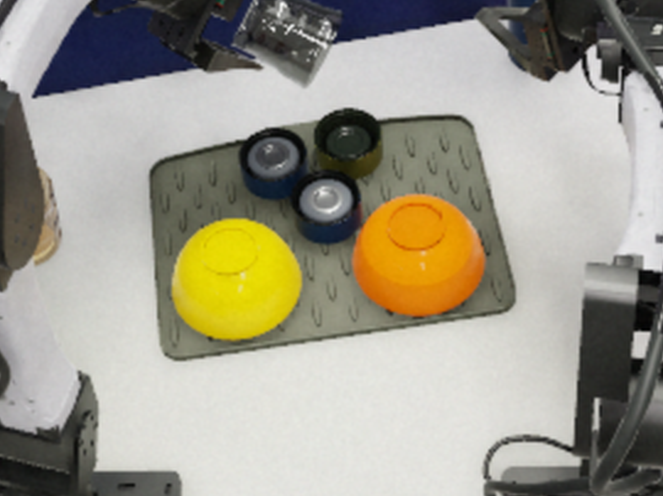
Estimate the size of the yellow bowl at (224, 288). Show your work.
Real span ≈ 11.5 cm
Opposite edges: (172, 278), (301, 278)
Apparent span = 301 - 172 = 129 px
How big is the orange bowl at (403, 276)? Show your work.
Real span ≈ 11.4 cm
Opposite edges: (354, 255), (483, 255)
Apparent span = 483 - 354 = 129 px
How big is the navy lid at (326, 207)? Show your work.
Real span ≈ 7.3 cm
Opposite edges: (321, 169), (331, 245)
Apparent span = √((331 - 321)² + (245 - 169)²) = 77 px
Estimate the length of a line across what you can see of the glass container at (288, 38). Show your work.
Real span ≈ 7.8 cm
Opposite edges: (245, 11), (329, 52)
Apparent span = √((329 - 245)² + (52 - 11)²) = 93 px
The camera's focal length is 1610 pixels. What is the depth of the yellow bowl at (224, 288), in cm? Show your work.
Distance from the camera = focal length · real span / apparent span = 1610 · 11.5 / 129 = 143.5 cm
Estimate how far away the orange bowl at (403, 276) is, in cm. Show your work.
Distance from the camera = focal length · real span / apparent span = 1610 · 11.4 / 129 = 142.3 cm
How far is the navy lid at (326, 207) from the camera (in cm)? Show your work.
Distance from the camera = focal length · real span / apparent span = 1610 · 7.3 / 77 = 152.6 cm
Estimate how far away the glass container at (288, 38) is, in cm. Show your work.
Distance from the camera = focal length · real span / apparent span = 1610 · 7.8 / 93 = 135.0 cm
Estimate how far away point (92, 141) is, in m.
1.61
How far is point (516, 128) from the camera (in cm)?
155.1
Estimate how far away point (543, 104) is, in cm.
156.8
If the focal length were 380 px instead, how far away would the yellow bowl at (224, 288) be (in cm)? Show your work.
Distance from the camera = focal length · real span / apparent span = 380 · 11.5 / 129 = 33.9 cm
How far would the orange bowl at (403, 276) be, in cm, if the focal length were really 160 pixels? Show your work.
Distance from the camera = focal length · real span / apparent span = 160 · 11.4 / 129 = 14.1 cm
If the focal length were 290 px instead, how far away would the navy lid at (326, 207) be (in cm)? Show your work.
Distance from the camera = focal length · real span / apparent span = 290 · 7.3 / 77 = 27.5 cm
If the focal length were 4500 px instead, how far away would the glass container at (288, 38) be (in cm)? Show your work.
Distance from the camera = focal length · real span / apparent span = 4500 · 7.8 / 93 = 377.4 cm
